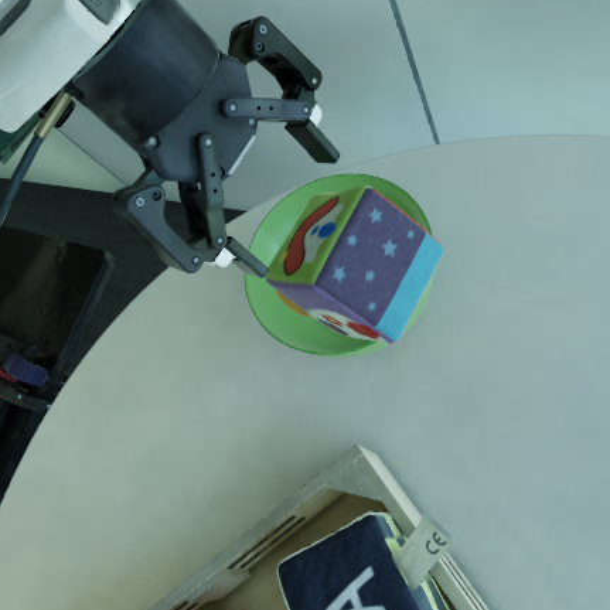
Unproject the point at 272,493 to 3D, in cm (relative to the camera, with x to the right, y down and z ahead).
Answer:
(-2.9, 15.4, 50.0)

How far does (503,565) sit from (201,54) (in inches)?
15.06

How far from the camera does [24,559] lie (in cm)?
56.2

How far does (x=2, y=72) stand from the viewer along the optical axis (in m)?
0.209

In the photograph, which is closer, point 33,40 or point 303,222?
point 33,40

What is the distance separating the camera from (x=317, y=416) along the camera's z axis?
0.508 m

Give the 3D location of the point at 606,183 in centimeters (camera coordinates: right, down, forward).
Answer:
(24.1, -10.0, 48.8)

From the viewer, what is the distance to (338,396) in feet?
1.664

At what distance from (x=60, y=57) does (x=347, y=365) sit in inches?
14.34

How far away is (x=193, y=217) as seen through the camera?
0.345 metres

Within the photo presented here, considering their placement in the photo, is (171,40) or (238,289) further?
(238,289)

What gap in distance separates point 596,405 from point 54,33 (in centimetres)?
41.7

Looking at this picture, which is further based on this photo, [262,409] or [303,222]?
[262,409]

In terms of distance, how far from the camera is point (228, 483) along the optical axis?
1.693 feet

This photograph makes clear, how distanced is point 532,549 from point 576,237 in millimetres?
233

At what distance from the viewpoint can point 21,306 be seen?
78.0 cm

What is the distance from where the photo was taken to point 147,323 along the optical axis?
605 millimetres
